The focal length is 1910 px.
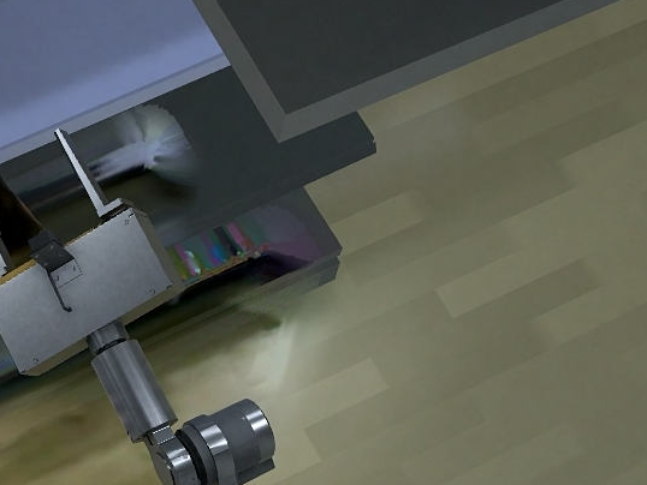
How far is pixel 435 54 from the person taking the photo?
2.812 feet

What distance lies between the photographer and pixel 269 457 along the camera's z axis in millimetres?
1759

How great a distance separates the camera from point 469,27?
0.865 meters

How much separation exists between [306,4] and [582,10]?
0.451 feet

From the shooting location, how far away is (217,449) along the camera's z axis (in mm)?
1709

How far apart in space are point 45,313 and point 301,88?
95.0cm

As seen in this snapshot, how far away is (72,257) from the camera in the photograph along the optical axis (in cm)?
174.2

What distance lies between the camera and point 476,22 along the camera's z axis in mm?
867

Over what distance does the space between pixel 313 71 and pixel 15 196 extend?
6.544 feet

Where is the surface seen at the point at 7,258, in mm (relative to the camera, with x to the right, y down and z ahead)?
(-294, 15, 1784)

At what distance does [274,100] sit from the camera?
83.4 centimetres

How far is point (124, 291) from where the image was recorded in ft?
5.677

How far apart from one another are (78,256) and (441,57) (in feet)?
3.044

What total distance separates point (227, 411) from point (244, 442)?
3.5 cm

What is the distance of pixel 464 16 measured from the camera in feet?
2.844

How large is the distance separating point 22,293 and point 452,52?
0.958m

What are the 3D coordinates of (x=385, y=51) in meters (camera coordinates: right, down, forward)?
(0.028, -0.085, 0.852)

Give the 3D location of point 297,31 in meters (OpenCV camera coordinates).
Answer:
(-0.011, -0.093, 0.849)
